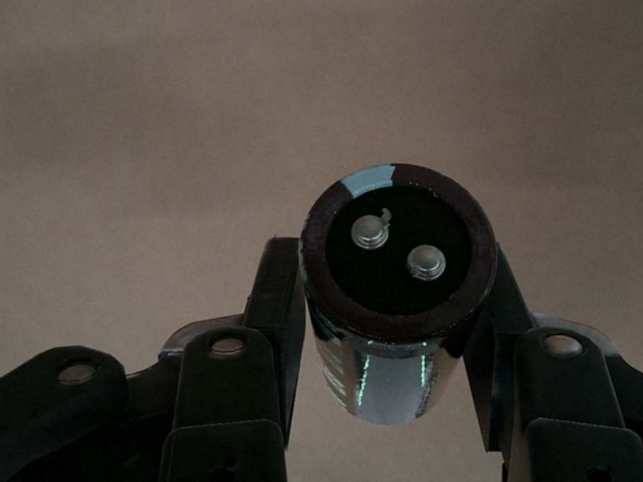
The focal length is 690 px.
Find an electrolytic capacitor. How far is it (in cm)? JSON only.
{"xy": [363, 265], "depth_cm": 10.5}
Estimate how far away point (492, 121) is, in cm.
22.2
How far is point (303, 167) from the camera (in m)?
0.235
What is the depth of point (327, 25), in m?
0.200
